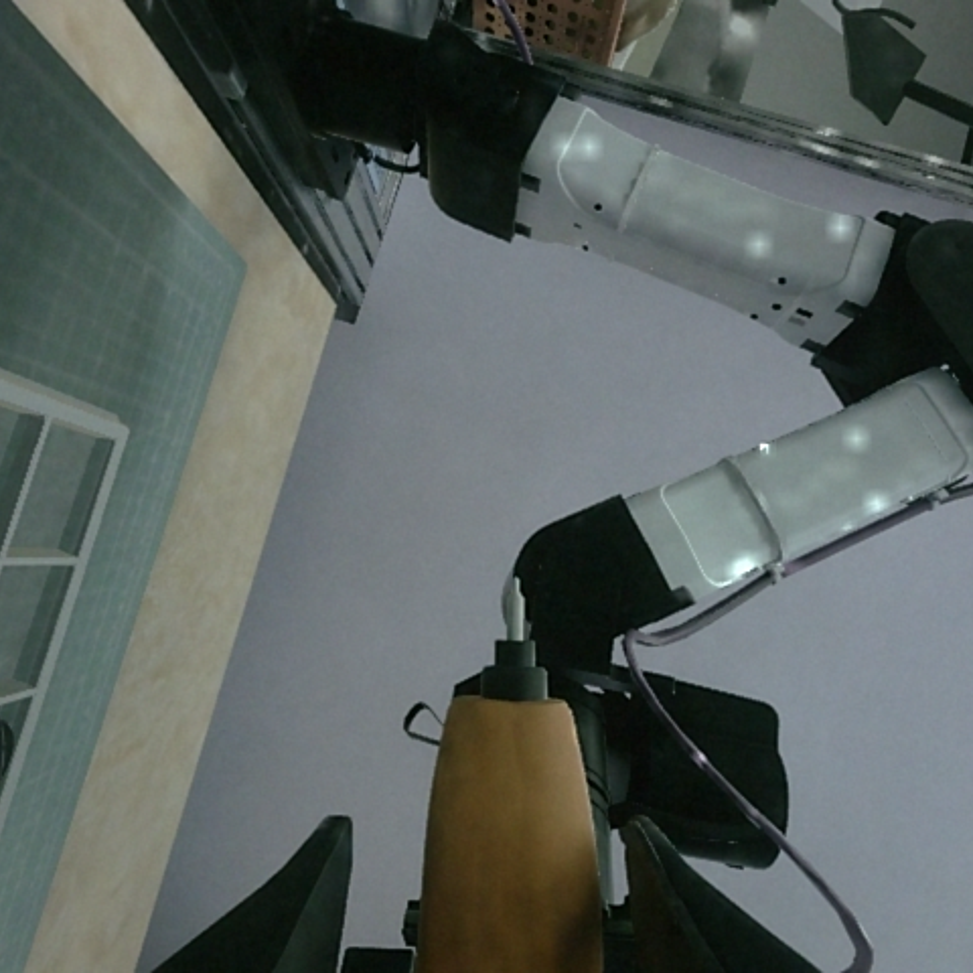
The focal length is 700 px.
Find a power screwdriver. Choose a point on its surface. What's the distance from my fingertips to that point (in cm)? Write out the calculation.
Where the fingertips would meet: pixel (487, 874), depth ≈ 16.9 cm
Power screwdriver: pixel (513, 878), depth ≈ 14.6 cm
Forward = object depth - fingertip depth = 14.6 - 16.9 = -2.3 cm
Right of the fingertips ≈ 0.5 cm
Down from the fingertips ≈ -1.2 cm
Straight-line distance = √(forward² + right² + down²) = √((-2.3)² + 0.5² + (-1.2)²) = 2.6 cm
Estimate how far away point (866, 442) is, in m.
0.337
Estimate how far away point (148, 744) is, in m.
0.512
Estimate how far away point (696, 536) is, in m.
0.313
